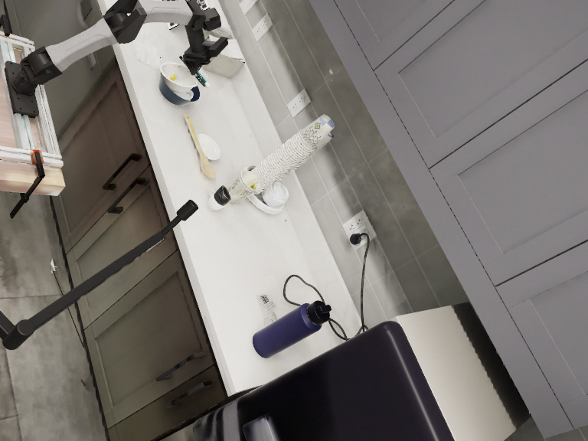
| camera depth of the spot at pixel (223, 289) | 5 ft. |
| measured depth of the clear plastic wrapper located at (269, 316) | 6 ft. |
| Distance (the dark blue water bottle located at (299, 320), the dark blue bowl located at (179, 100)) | 3 ft. |
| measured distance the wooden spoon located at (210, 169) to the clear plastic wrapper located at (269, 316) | 2 ft. |
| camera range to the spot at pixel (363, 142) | 6 ft. |
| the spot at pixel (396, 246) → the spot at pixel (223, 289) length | 2 ft. |
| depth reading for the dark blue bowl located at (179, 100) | 6 ft. |
